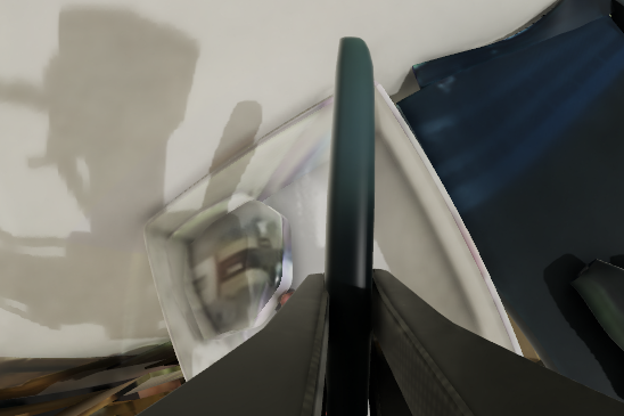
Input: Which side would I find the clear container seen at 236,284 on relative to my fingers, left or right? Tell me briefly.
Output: Should be left.
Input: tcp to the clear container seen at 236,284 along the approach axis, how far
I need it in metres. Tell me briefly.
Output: It's 0.075 meters.
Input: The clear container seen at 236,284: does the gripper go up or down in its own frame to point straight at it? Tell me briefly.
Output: Move the gripper down.
